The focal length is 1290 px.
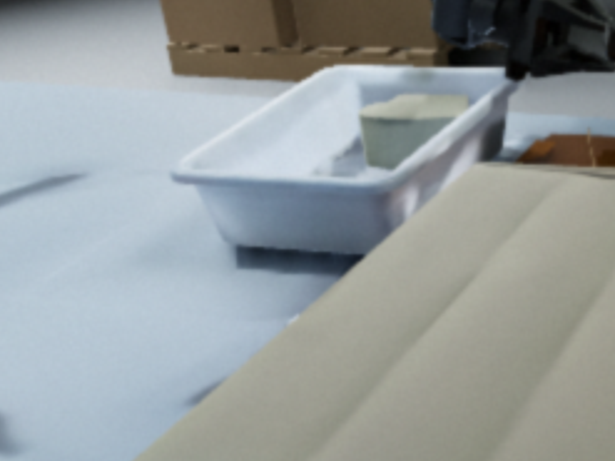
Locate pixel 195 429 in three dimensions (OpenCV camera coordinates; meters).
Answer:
(-0.056, 0.100, 0.644)

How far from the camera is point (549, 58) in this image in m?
1.234

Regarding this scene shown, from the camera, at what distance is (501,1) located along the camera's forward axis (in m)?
1.251

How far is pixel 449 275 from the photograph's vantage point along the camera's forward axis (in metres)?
0.768

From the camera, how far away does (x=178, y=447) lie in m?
0.631

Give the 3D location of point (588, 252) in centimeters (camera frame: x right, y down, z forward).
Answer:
(16.8, 1.3, 76.5)

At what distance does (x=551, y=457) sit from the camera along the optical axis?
56.9cm

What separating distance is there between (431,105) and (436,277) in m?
0.623

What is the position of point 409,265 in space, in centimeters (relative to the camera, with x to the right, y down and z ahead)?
(6.3, 2.2, 79.2)

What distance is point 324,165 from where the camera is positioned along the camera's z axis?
1.414 m

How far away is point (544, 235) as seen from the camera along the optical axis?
80.0cm

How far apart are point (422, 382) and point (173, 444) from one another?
0.129 meters

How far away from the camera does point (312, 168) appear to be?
1.397 metres

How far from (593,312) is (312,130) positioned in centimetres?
74.9

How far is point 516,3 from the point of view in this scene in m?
1.230
